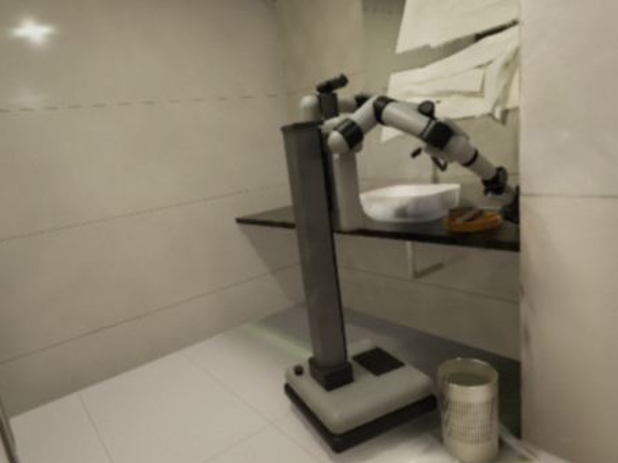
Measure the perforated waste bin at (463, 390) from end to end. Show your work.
Actual size ≈ 35.7 cm
Edge pixels: (467, 358), (467, 462)
Size in the image = 462 - 358 = 104 px
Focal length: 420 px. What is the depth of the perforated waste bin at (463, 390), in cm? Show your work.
Distance = focal length × actual size / size in the image = 420 × 35.7 / 104 = 144.2 cm
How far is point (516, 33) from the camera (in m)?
1.699
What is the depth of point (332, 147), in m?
1.422
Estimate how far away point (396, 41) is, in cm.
215.8
